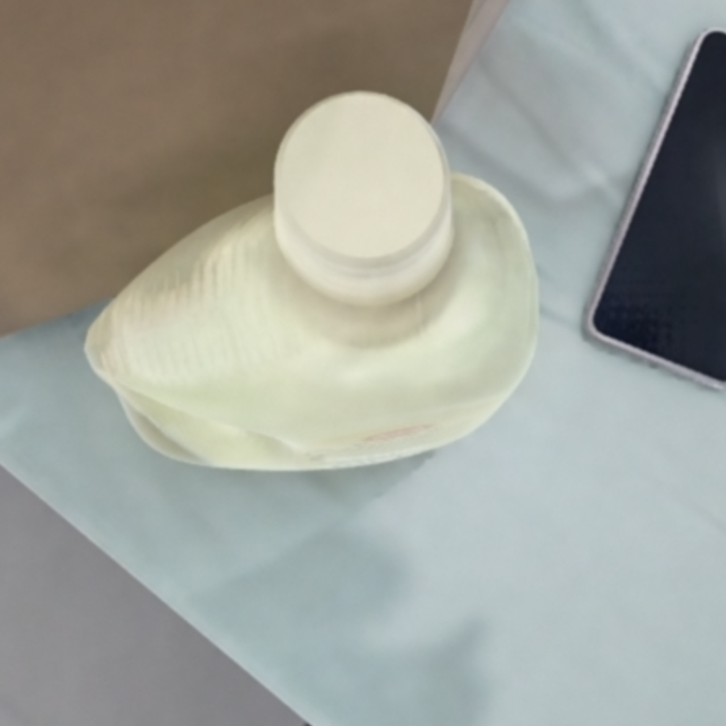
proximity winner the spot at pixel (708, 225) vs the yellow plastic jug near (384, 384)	The yellow plastic jug near (384, 384)
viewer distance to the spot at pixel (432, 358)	48.5 cm
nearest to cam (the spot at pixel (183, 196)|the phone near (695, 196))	The spot at pixel (183, 196)
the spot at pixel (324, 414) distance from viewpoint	50.0 cm
